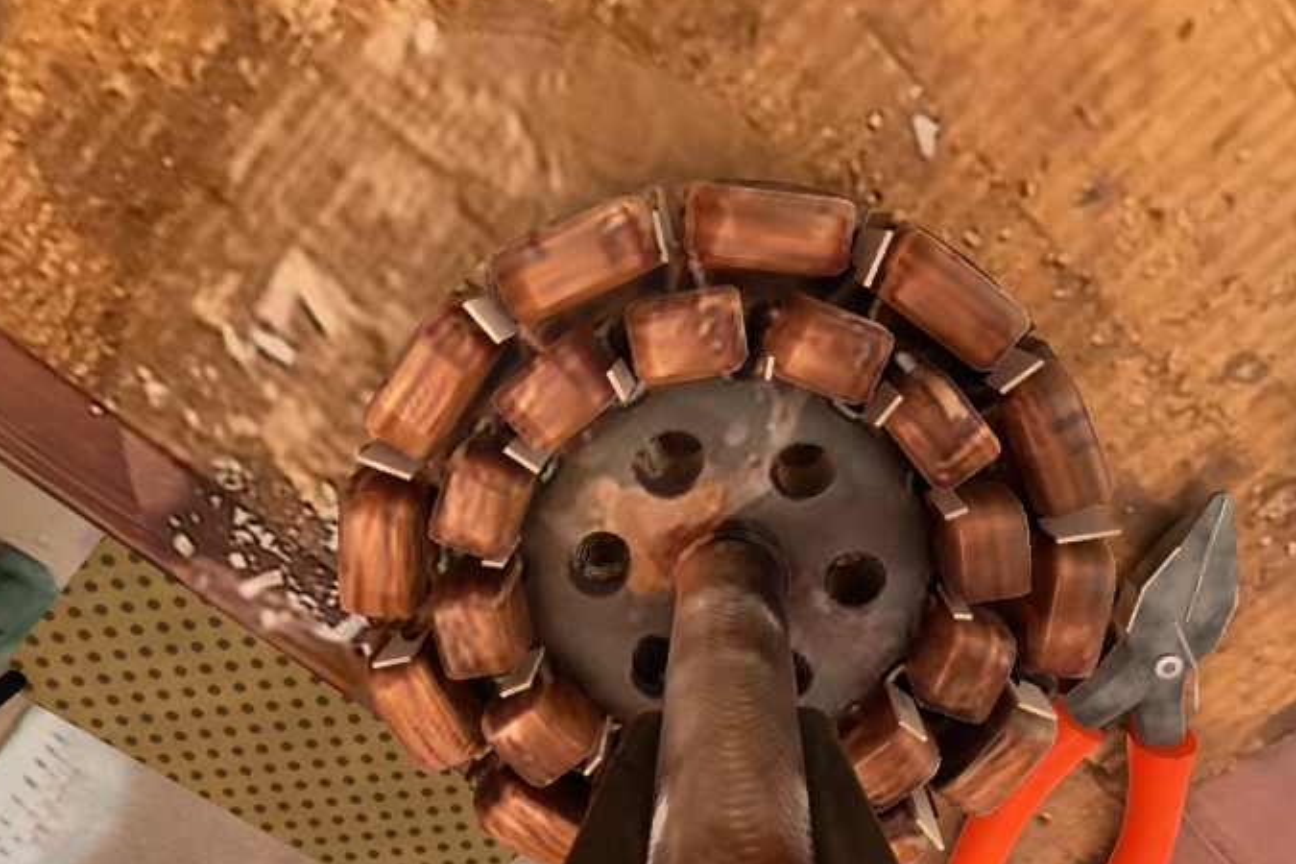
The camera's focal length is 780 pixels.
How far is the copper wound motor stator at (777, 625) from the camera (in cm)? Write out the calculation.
Real size: about 12.4 cm
Edge pixels: (410, 338), (1003, 802)
Size in the image = sqrt((1003 - 410)^2 + (802 - 338)^2) = 753 px
Depth = focal length * real size / size in the image = 780 * 12.4 / 753 = 12.8 cm
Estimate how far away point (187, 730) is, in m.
0.730
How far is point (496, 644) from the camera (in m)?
0.125
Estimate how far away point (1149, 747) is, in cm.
19.5
